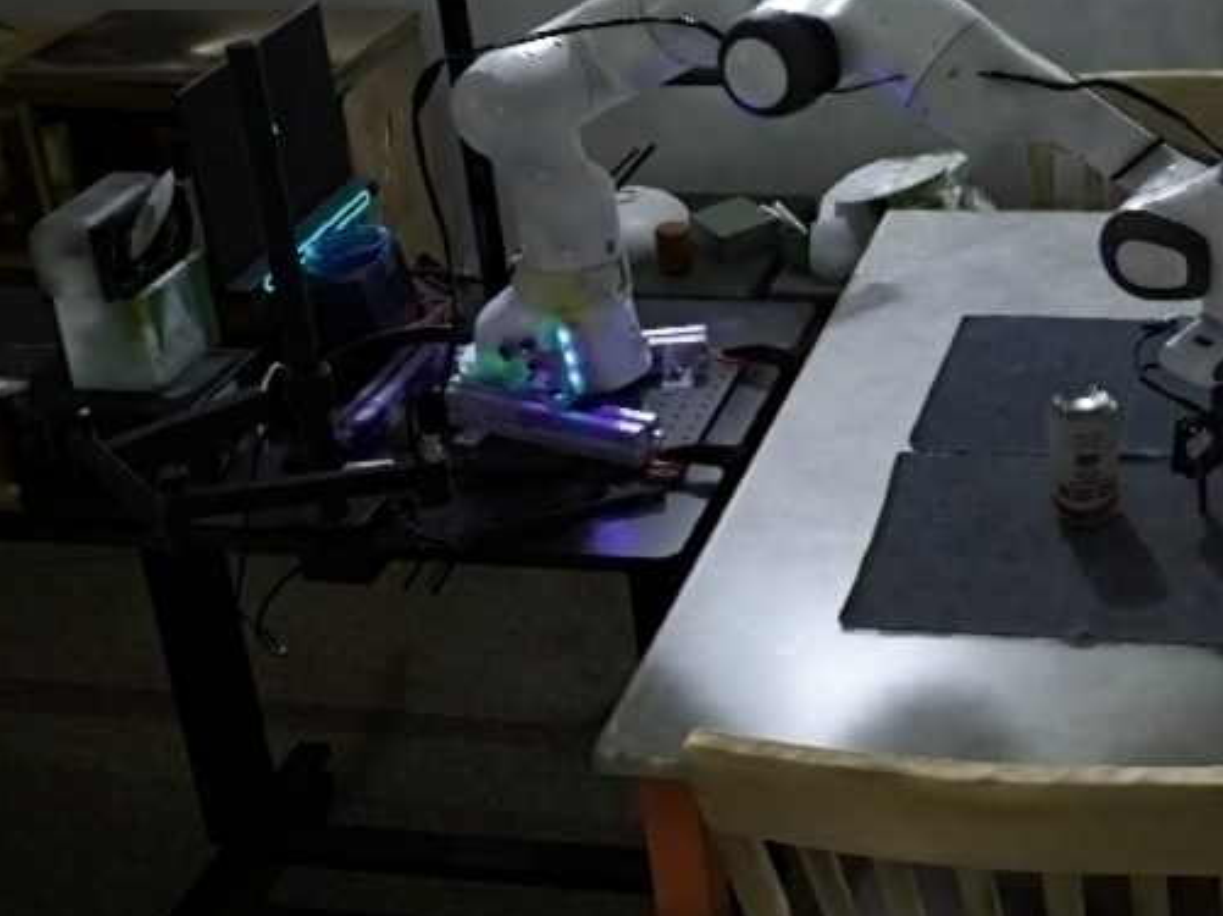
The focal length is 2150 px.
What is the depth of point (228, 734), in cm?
269.8
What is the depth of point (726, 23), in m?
2.075
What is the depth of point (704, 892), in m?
1.861
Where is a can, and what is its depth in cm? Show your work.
Location: (1094, 487)
Endpoints: (1082, 385), (1082, 525)
Apparent size = 525 − 385 = 140 px
True size ≈ 13.4 cm
Distance from the camera = focal length × true size ÷ apparent size = 2150 × 13.4 ÷ 140 = 205.8 cm
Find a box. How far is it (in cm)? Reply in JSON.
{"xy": [1, 438], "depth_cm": 227.1}
